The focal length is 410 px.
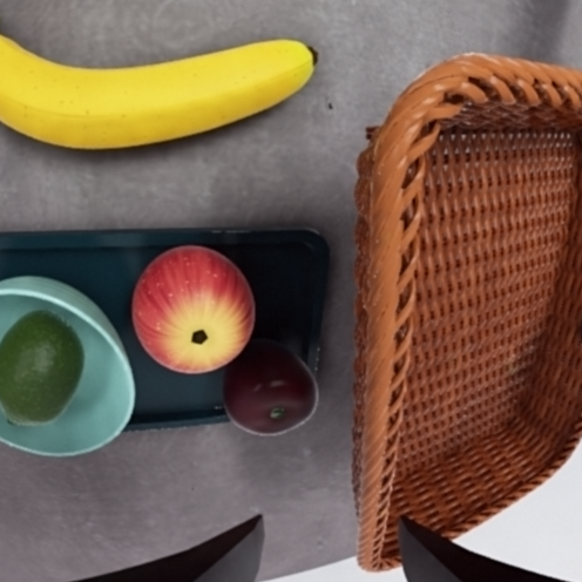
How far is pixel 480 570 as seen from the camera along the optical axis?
72 millimetres

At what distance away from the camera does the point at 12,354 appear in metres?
0.20

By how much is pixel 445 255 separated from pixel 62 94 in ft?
0.67

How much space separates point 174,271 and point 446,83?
0.507 feet

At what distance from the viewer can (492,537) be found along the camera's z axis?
59.2cm

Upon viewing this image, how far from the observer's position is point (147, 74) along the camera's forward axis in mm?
175

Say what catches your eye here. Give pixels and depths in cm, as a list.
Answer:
- dark purple fruit (265, 388): 24.7 cm
- yellow banana (133, 112): 17.4 cm
- green avocado (48, 349): 20.3 cm
- red yellow fruit (215, 297): 20.1 cm

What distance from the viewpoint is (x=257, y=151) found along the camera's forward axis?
244 millimetres

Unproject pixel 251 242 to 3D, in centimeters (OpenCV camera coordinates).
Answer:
(-2.5, -3.0, 25.9)

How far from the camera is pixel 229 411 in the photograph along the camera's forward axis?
0.847 ft

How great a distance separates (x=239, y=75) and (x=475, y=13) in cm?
20.0

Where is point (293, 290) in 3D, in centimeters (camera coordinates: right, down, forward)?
(0.2, 0.0, 29.5)

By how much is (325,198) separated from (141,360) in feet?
0.57

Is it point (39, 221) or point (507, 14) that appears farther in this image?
point (507, 14)

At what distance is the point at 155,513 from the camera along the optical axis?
36.9cm

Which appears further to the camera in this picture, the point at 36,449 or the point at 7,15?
the point at 36,449

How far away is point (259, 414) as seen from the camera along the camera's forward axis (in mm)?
256

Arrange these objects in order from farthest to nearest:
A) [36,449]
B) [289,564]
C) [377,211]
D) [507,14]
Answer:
[289,564]
[507,14]
[36,449]
[377,211]
